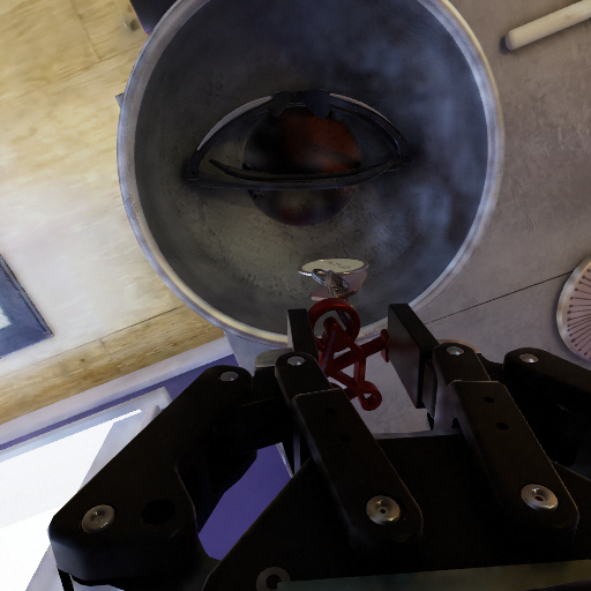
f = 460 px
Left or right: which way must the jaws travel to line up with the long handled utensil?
right

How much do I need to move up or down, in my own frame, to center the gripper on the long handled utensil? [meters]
up: 0.122

